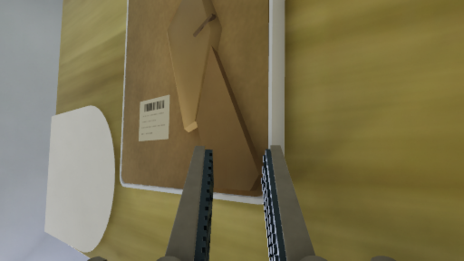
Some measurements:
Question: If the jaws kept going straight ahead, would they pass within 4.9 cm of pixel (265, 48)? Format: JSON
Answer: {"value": true}

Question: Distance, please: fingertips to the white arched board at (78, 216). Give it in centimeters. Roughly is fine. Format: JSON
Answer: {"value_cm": 29}

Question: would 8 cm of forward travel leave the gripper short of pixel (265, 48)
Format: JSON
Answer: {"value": false}

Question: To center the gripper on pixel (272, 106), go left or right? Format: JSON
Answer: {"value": "right"}

